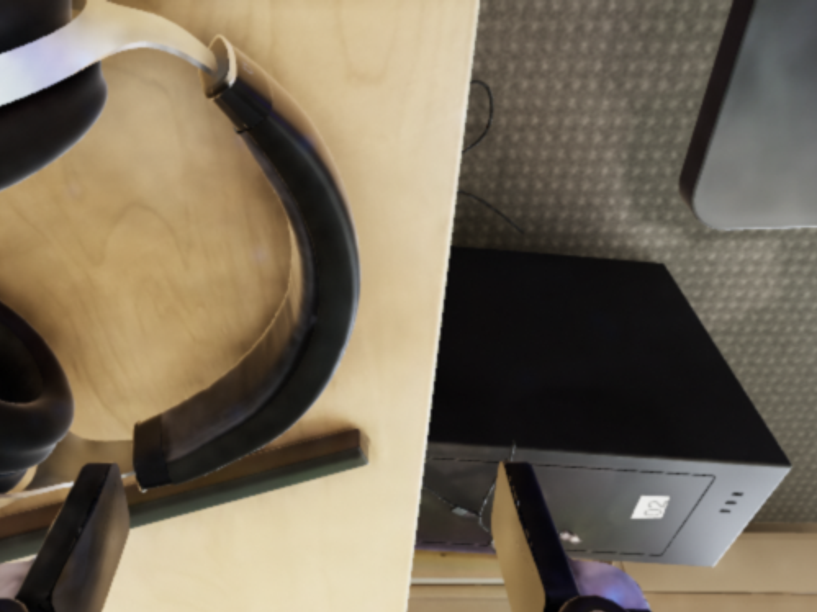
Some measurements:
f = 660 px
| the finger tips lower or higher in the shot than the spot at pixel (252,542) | Higher. |
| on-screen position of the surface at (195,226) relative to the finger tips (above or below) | Above. |
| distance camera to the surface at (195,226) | 10.6 inches. |
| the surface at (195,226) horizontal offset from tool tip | Left 2.0 inches. |
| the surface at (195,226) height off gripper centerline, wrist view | Up 0.5 inches. |
